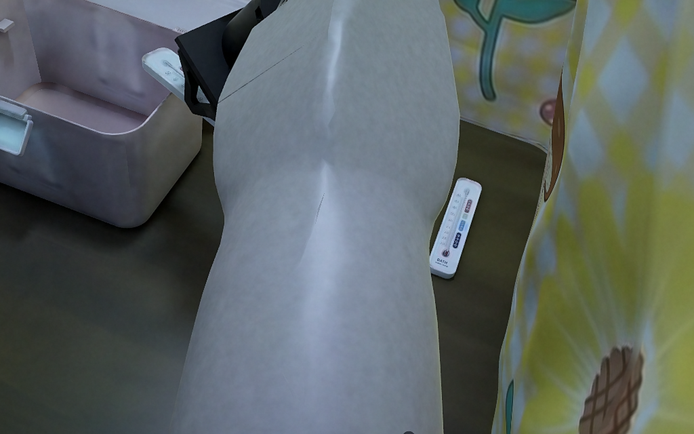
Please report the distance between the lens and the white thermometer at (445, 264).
approximately 68.6 centimeters

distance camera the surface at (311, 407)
approximately 21.8 centimeters

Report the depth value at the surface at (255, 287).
approximately 24.5 centimeters

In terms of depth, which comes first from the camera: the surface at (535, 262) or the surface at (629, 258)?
the surface at (629, 258)

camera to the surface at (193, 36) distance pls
approximately 45.8 centimeters

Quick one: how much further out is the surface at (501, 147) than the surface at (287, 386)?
approximately 61.3 centimeters

